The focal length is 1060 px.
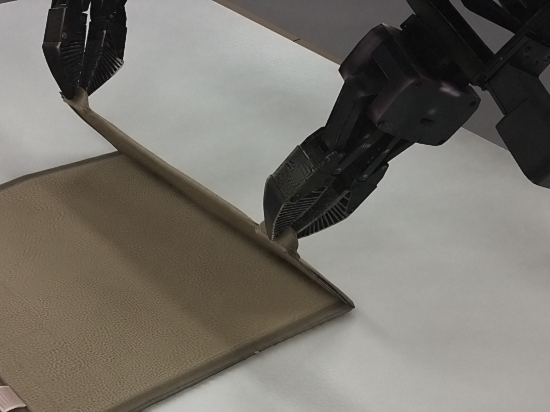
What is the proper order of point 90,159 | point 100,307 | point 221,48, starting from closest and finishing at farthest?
point 100,307, point 90,159, point 221,48

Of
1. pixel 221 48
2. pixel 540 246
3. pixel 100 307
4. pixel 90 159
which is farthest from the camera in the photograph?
pixel 221 48

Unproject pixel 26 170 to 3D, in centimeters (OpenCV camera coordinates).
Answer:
(-23.9, -3.5, 102.4)

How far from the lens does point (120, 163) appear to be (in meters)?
1.027

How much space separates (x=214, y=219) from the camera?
941 millimetres

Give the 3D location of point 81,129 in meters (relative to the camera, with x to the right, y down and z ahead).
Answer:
(-0.201, -0.079, 1.102)

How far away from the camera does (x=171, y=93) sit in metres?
1.182

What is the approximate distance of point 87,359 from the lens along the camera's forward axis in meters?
0.769

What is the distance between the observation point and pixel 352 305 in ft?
2.721

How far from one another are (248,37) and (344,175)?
0.613 metres

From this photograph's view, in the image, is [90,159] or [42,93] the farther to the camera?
[42,93]

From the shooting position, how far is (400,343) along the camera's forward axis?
802mm

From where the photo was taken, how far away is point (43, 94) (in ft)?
3.852

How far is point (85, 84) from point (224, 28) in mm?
424

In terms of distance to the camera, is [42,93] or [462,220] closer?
[462,220]

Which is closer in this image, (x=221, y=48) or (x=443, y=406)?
(x=443, y=406)

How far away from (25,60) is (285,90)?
315 mm

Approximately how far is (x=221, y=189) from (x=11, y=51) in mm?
422

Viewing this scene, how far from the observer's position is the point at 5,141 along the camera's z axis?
1.075 m

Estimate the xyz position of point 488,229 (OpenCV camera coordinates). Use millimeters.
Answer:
(190, 21, 946)

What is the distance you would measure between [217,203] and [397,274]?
0.539 ft

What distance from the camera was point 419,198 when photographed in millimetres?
992

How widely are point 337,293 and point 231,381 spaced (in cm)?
11.8
